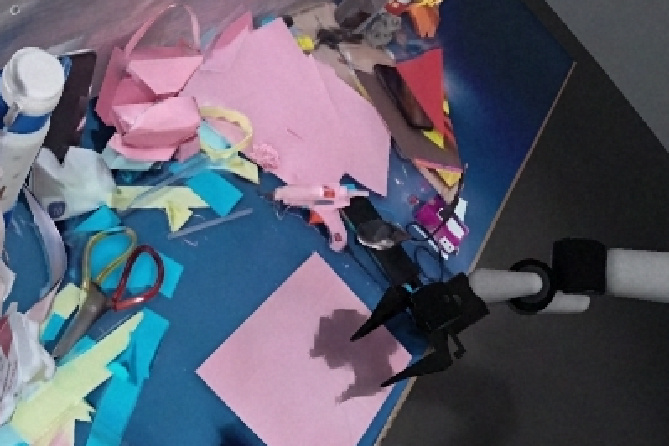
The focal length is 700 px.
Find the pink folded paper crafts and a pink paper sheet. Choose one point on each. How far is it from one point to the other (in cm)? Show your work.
Pink folded paper crafts: at (163, 74), depth ≈ 78.0 cm
Pink paper sheet: at (316, 421), depth ≈ 84.3 cm
Offset in the image plane ≈ 45.9 cm
Depth offset = 84.3 - 78.0 = 6.3 cm
Distance = sqrt(offset in the image plane^2 + depth offset^2) = sqrt(45.9^2 + 6.3^2) = 46.3 cm
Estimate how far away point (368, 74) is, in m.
1.328
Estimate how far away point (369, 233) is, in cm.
105.9
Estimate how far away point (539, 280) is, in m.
0.731
